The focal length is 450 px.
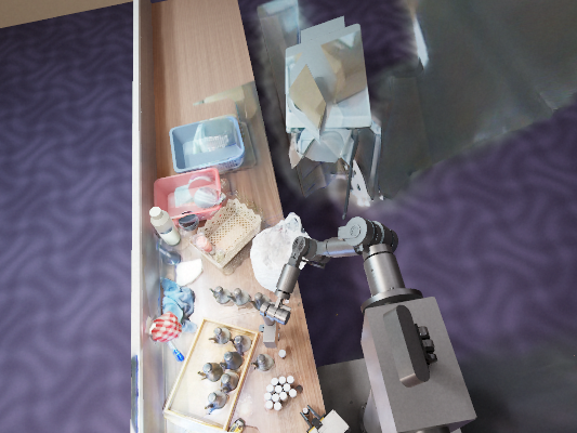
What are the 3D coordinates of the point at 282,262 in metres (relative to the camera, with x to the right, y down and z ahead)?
(-0.027, 0.188, 1.816)

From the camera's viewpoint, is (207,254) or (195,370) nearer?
(195,370)

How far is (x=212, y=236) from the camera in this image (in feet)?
6.820

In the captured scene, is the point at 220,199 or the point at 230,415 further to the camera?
the point at 220,199

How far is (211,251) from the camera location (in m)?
2.037

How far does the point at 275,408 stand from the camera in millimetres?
1612

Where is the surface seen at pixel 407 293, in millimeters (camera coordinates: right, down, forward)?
(300, 195, 1123)

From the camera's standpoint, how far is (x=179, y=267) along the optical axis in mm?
2003

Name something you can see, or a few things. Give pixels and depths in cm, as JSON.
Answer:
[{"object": "wooden tray", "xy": [183, 403], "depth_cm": 169.5}, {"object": "beige rectangular basket", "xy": [239, 219], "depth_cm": 211.6}, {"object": "blue cloth", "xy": [180, 299], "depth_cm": 186.5}, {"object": "silvery rounded package", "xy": [206, 198], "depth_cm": 205.7}, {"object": "flat white sheet", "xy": [183, 269], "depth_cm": 199.6}, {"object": "dark pot", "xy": [212, 376], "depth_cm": 169.7}]

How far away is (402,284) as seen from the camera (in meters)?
1.187

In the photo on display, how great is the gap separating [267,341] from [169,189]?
39.09 inches

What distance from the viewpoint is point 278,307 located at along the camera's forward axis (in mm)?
1518

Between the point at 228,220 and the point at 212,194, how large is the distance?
153 millimetres

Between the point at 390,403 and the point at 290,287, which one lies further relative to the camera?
the point at 290,287

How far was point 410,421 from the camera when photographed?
0.955 meters

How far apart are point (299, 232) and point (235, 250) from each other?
30.9 cm

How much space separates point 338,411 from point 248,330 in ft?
1.827

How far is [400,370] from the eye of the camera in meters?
0.870
